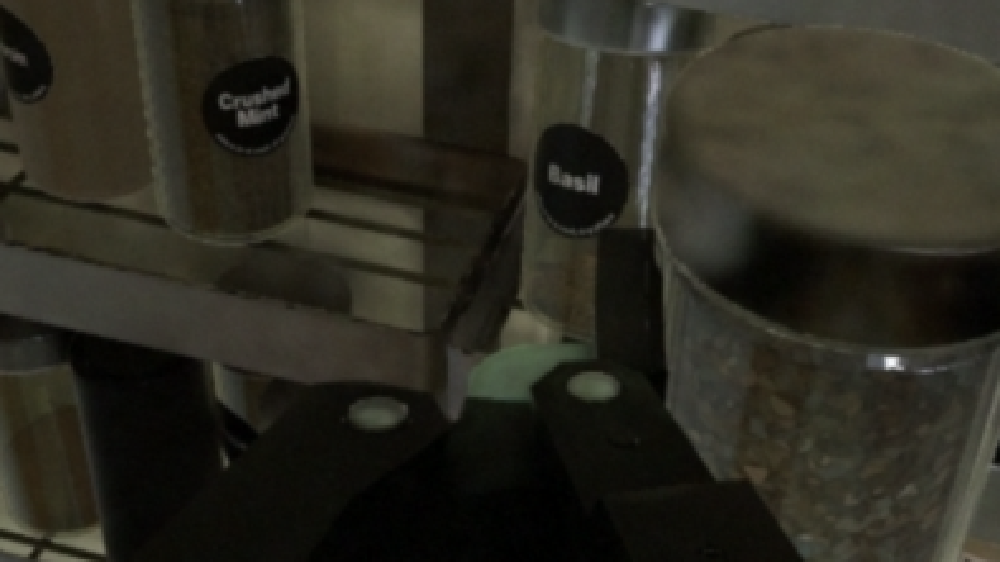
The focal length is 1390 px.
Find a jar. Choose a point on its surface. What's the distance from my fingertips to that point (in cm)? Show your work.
Where the fingertips would meet: pixel (819, 305), depth ≈ 17.2 cm
Jar: pixel (208, 92), depth ≈ 35.5 cm
Forward = object depth - fingertip depth = 35.5 - 17.2 = 18.3 cm
Right of the fingertips ≈ -13.2 cm
Down from the fingertips ≈ -4.6 cm
Straight-line distance = √(forward² + right² + down²) = √(18.3² + (-13.2)² + (-4.6)²) = 23.0 cm
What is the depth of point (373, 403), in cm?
11.7
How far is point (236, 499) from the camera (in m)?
0.104
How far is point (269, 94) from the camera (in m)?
0.363
